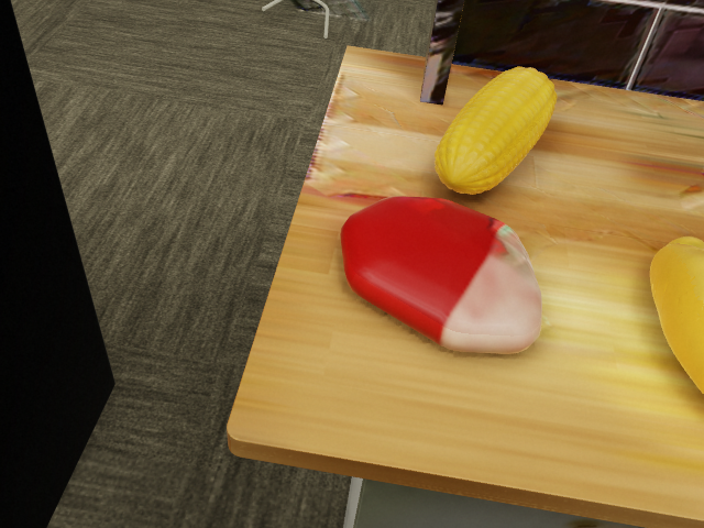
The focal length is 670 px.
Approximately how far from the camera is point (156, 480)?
0.78 metres

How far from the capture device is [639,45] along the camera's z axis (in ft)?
1.16

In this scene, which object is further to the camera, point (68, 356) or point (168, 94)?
point (168, 94)

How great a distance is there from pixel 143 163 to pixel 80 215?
162 mm

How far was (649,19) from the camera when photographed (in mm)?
343

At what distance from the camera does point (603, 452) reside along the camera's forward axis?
0.676ft

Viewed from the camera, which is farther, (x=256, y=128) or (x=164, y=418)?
(x=256, y=128)

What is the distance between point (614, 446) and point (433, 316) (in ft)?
0.22

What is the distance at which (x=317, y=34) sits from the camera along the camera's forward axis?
1.60 metres

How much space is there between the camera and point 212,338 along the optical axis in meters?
0.93

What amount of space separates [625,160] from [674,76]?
7.8 cm

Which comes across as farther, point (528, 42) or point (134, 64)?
point (134, 64)

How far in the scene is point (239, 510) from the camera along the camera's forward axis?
0.76 meters

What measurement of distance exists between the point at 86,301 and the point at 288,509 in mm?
323

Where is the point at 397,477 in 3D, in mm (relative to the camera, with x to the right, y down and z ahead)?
(14, 64, 201)

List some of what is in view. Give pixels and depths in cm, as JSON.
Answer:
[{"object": "yellow corn", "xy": [509, 120], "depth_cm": 28.2}]

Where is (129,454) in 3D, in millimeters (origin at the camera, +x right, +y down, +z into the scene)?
(-263, 225, 795)

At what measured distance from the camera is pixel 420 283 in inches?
8.97
